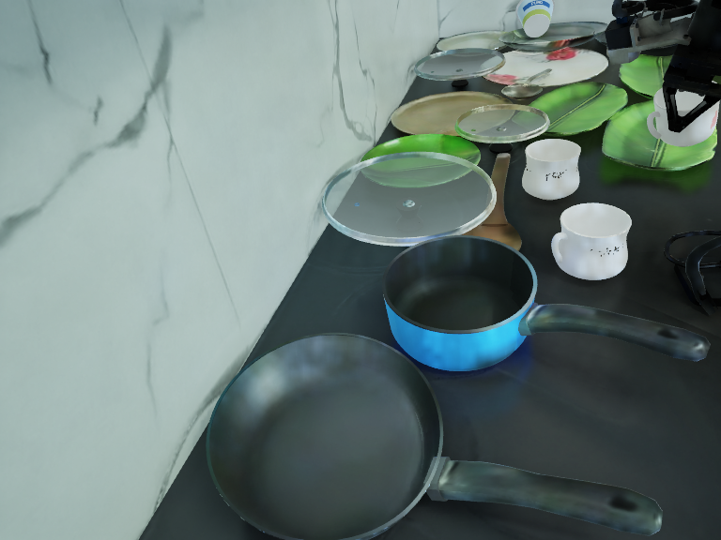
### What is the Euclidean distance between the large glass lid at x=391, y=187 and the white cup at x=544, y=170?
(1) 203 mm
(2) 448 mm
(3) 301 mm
(1)

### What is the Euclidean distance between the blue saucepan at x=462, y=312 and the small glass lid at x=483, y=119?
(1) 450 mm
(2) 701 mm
(1)

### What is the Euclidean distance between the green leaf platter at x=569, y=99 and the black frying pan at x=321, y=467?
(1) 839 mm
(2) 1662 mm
(1)

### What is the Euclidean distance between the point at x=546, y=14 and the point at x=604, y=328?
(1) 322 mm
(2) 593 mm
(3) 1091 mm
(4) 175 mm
(3)

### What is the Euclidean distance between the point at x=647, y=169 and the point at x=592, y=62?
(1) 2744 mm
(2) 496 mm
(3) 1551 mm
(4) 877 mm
(2)

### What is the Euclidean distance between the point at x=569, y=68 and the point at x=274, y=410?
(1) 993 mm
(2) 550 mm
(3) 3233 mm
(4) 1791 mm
(1)

